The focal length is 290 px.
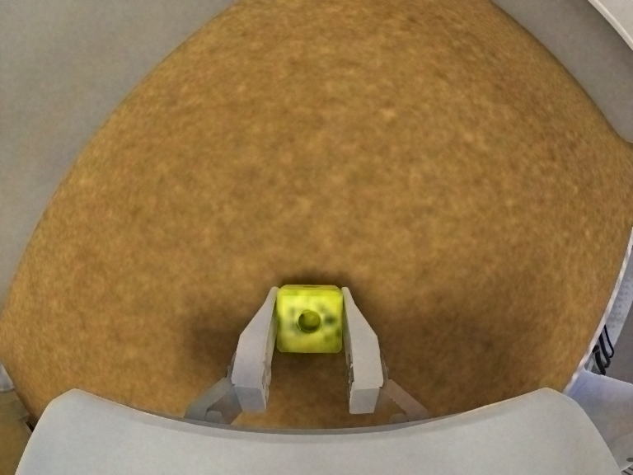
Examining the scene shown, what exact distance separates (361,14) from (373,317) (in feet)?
0.83

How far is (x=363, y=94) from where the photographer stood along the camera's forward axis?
0.19 meters

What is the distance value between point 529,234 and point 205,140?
257 millimetres

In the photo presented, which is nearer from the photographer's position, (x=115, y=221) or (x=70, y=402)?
(x=70, y=402)

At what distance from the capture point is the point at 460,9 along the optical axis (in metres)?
0.21

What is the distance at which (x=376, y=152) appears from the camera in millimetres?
189

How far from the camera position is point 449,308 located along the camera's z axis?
17.8cm

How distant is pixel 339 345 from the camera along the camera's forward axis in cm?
14.3

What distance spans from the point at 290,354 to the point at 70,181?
0.24m

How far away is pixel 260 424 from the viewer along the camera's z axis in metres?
0.17

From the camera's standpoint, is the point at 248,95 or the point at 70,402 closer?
the point at 70,402

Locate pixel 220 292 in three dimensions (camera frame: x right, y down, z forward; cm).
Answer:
(-6.3, 3.6, 17.9)

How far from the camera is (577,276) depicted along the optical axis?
7.11 inches

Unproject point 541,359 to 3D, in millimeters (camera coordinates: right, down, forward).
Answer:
(189, 102, 174)

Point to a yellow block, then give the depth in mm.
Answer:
[321, 315], 144 mm

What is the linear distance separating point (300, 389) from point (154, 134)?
0.22m

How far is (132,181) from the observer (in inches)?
7.33
